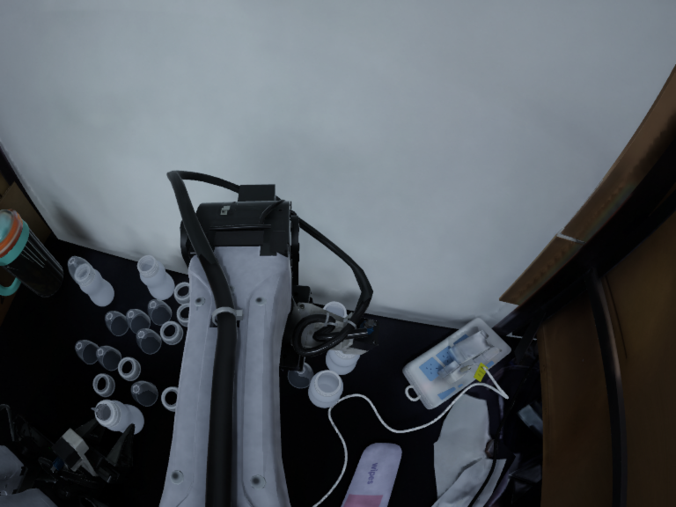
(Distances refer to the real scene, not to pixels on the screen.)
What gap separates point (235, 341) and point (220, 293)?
0.029m

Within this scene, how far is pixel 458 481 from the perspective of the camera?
44.8 cm

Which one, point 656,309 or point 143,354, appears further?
point 143,354

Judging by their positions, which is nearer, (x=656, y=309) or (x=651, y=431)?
(x=651, y=431)

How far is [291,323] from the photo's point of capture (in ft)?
1.089

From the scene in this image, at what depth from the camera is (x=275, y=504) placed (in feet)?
0.326

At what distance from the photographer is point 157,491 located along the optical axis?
394 millimetres

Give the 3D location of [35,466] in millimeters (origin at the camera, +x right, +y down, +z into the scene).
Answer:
(-443, 313, 270)

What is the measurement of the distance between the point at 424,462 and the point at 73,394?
0.653m

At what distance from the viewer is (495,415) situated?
1.727ft

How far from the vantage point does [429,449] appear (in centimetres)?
48.8

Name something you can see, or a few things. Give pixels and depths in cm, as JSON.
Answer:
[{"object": "bottle", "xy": [321, 386], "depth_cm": 53.7}, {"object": "cap", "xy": [137, 389], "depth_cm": 44.8}, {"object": "white power cable", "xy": [481, 366], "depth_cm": 45.8}, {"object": "white plug adapter", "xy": [450, 372], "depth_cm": 51.4}]

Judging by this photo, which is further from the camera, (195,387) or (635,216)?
(635,216)

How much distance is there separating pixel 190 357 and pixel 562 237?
18.63 inches

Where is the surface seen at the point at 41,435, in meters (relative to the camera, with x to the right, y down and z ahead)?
(-0.553, 0.339, 0.380)

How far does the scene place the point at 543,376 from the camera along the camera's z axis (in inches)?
17.30

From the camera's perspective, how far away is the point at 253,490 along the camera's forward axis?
10.2 cm

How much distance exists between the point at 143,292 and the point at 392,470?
0.563m
